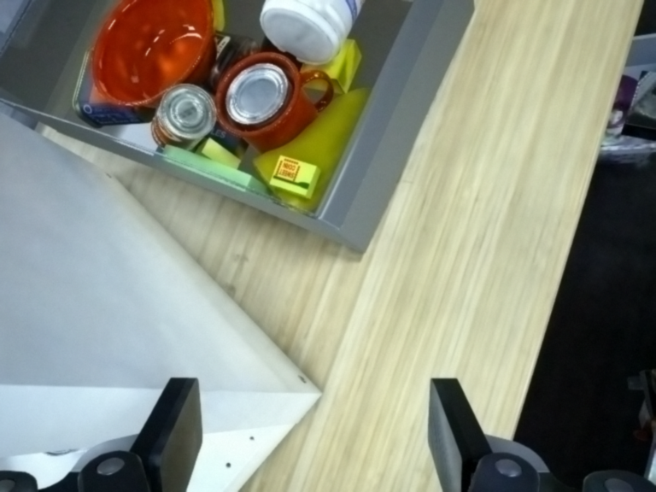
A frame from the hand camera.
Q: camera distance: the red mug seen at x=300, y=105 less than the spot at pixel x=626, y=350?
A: Yes
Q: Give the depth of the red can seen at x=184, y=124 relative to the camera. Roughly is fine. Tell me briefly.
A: Roughly 50 cm.
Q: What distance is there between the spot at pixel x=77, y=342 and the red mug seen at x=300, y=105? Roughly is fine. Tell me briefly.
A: It comes to 33 cm.
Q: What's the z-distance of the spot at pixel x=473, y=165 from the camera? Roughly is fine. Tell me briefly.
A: It's roughly 49 cm from the lens.
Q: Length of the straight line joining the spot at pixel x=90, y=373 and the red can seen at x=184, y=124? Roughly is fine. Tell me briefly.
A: Approximately 32 cm.
